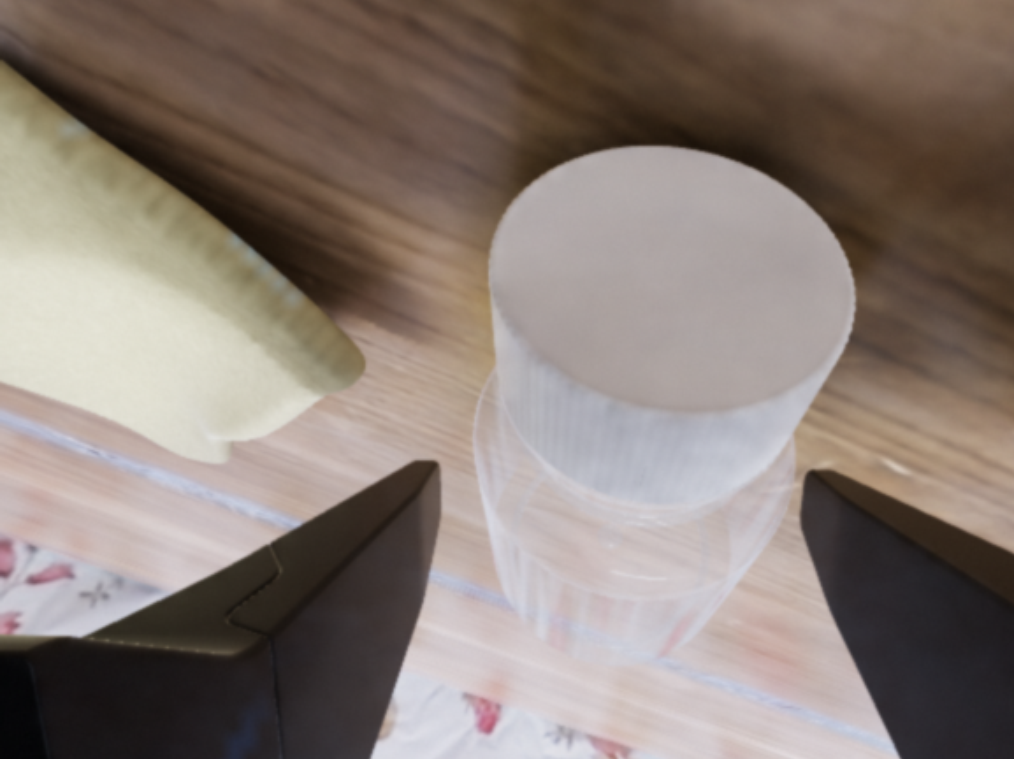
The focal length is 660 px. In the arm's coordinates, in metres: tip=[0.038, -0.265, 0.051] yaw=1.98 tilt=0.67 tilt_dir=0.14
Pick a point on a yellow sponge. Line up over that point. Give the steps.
Yellow sponge: at (174, 310)
Going straight down, the gripper lands at: (642, 372)
Gap right in the image ≈ -0.090 m
Gap up in the image ≈ 0.004 m
Image right, in the arm's axes = (cos(yaw), sin(yaw)) = (cos(1.98), sin(1.98)) = (-0.398, 0.917)
Image up, in the arm's axes = (-sin(yaw), cos(yaw)) = (-0.917, -0.398)
Move = gap right · image right + gap up · image up = -0.090 · (-0.398, 0.917) + 0.004 · (-0.917, -0.398) = (0.032, -0.084) m
Target = tip + move = (0.038, -0.265) + (0.032, -0.084) = (0.070, -0.349) m
Length of the move = √(0.032² + (-0.084)²) = 0.090 m
Lined up before moving (within 0.02 m)? 0.090 ≥ 0.02, so no
